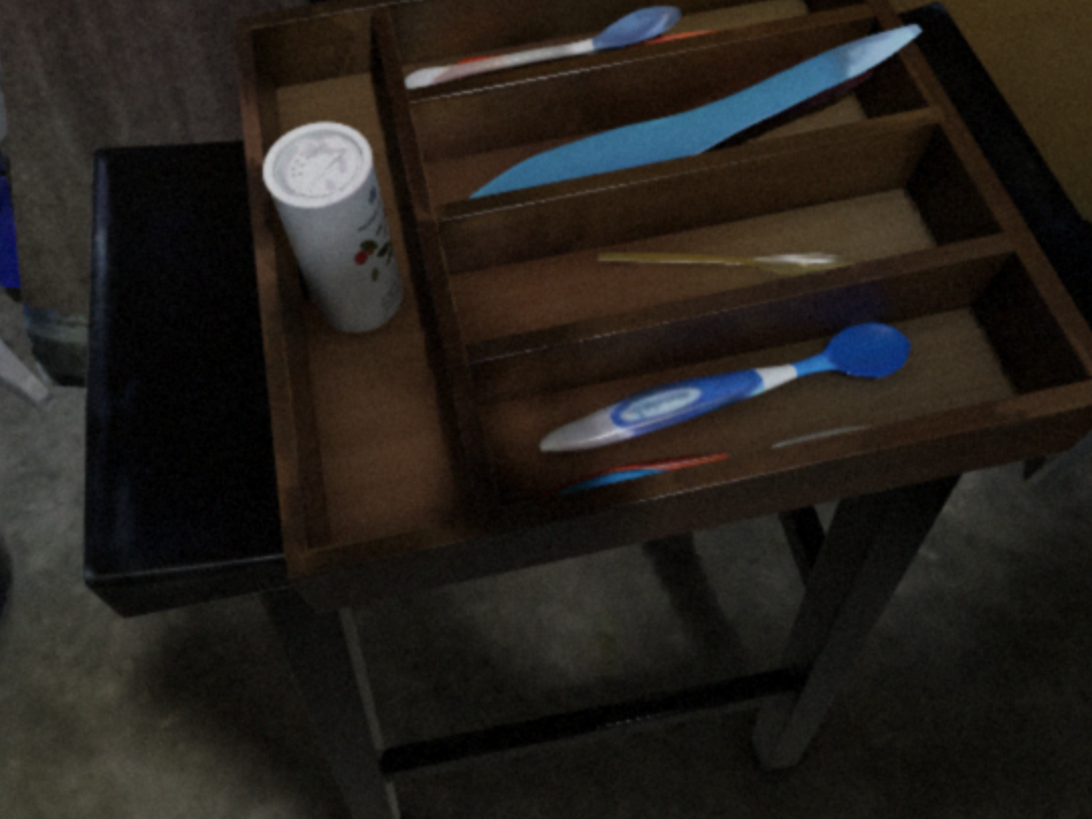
Question: What is the longest measurement of the white can at column 350, row 288?
A) 7.5 inches
B) 0.9 inches
C) 3.7 inches
D) 1.8 inches
Answer: C

Question: How broad is the white can at column 350, row 288?
A) 1.6 inches
B) 2.2 inches
Answer: A

